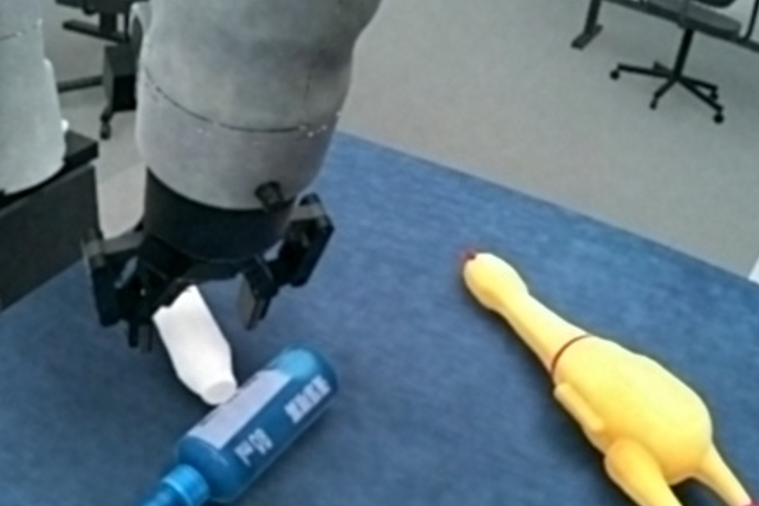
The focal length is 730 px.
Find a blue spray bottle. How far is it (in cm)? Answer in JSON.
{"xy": [253, 446], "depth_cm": 38.4}
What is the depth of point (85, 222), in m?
0.71
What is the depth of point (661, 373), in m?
0.43
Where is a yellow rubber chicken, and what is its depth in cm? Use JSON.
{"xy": [638, 392], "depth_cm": 41.7}
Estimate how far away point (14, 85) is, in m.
0.57
